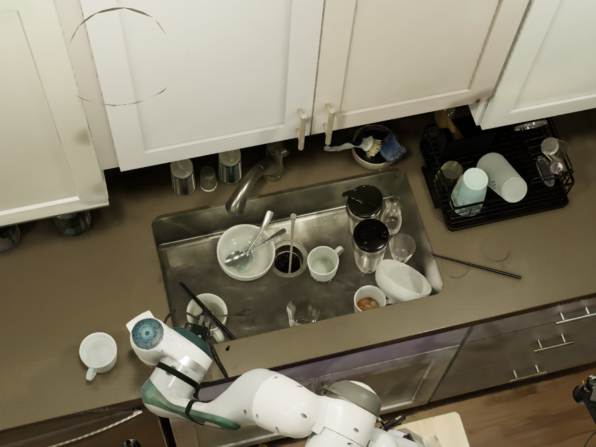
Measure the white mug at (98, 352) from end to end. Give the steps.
True size ≈ 10.1 cm
Endpoints: (93, 333), (104, 372)
Apparent size = sqrt((104 - 93)^2 + (372 - 333)^2) = 41 px
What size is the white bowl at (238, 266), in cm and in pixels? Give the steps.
True size ≈ 16.3 cm
Endpoints: (217, 252), (275, 252)
Apparent size = 275 - 217 = 58 px
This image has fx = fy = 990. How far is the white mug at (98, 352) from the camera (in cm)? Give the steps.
Distance from the camera = focal length * true size / apparent size = 990 * 10.1 / 41 = 243.9 cm
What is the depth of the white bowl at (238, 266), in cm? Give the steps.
Distance from the camera = focal length * true size / apparent size = 990 * 16.3 / 58 = 278.2 cm
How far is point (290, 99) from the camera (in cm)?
199.4
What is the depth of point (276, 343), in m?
2.53
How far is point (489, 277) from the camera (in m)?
2.64
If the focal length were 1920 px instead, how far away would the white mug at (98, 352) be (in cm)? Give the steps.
Distance from the camera = focal length * true size / apparent size = 1920 * 10.1 / 41 = 473.0 cm
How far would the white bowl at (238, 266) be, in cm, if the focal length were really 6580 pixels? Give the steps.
Distance from the camera = focal length * true size / apparent size = 6580 * 16.3 / 58 = 1849.2 cm
